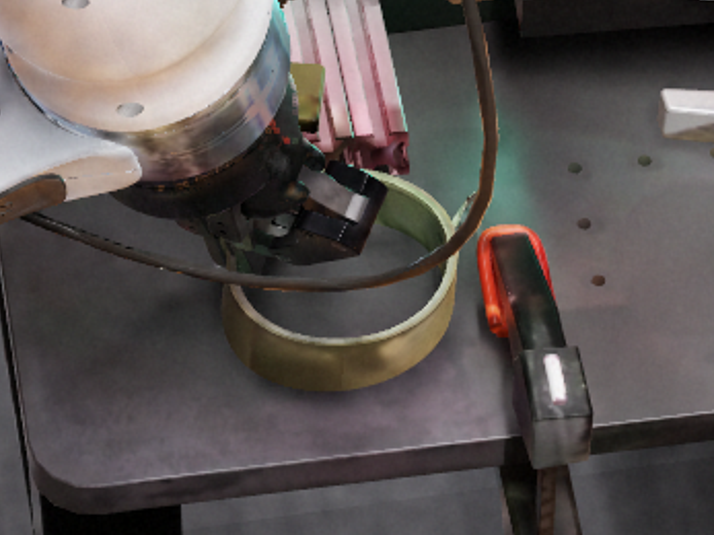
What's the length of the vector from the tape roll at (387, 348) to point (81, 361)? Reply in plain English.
Measured in 3D, the distance from the tape roll at (387, 348) to point (81, 361) is 11cm.
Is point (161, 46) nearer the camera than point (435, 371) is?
yes
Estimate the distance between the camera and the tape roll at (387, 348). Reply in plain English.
The camera is separated from the tape roll at (387, 348) by 175cm.
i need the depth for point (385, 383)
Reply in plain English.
Point (385, 383) sits 178cm from the camera.
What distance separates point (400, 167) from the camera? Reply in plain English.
The distance between the camera and point (400, 167) comes out to 183cm.
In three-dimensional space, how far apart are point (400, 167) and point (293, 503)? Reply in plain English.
The 3D distance between point (400, 167) and point (293, 503) comes to 95cm.
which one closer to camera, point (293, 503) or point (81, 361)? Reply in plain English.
Of point (293, 503) and point (81, 361), the shallower in depth is point (81, 361).
